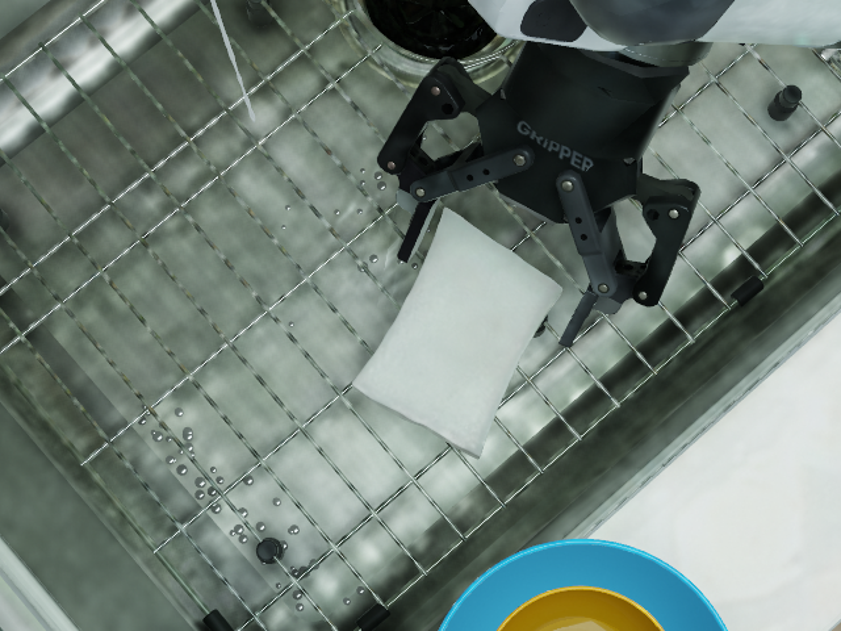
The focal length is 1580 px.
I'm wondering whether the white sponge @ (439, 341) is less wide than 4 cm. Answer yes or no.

No.

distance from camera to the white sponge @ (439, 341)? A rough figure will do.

Roughly 82 cm from the viewpoint.

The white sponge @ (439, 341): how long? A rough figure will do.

It comes to about 10 cm.

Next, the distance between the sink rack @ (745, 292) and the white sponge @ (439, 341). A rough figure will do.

About 17 cm apart.

